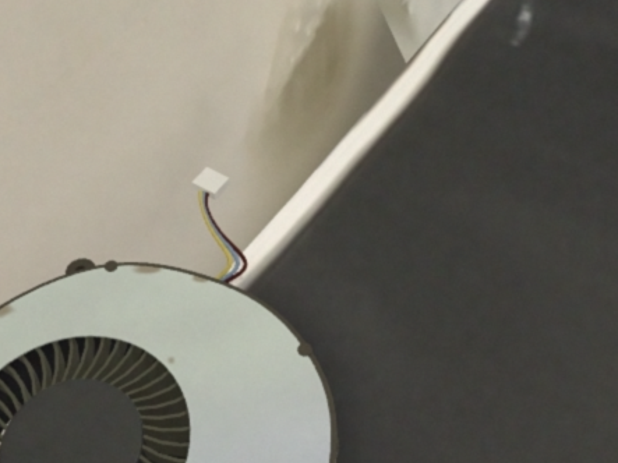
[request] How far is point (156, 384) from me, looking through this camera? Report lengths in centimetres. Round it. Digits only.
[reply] 15
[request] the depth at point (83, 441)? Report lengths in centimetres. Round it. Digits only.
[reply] 14
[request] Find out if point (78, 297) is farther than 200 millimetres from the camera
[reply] No
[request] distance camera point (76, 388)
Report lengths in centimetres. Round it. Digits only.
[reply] 15
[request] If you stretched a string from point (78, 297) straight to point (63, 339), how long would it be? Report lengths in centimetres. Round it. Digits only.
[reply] 1
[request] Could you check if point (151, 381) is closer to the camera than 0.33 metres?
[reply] Yes
